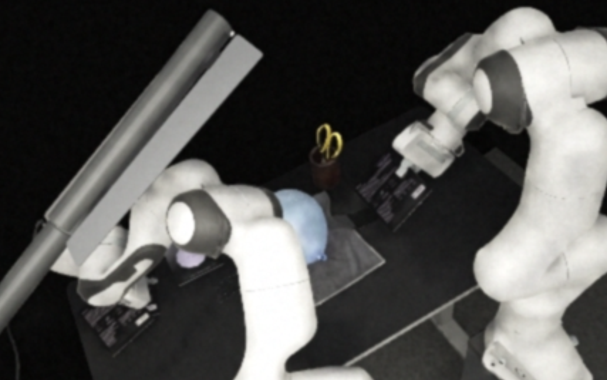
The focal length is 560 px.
Query: Say the depth of point column 128, row 282. Answer in a sentence.
Result: That's 109.3 centimeters.
Query: Pick the farther one: point column 431, row 241 or point column 587, row 51. Answer in a sentence.
Result: The more distant is point column 431, row 241.
Query: If I'm looking through this camera, how far away is point column 468, row 107? Answer in a sentence.
Result: I'd estimate 117.7 centimeters.
Query: please estimate depth for the face mask packet at pixel column 393, row 190
Answer in a sentence.
Result: The depth is 135.4 centimeters.
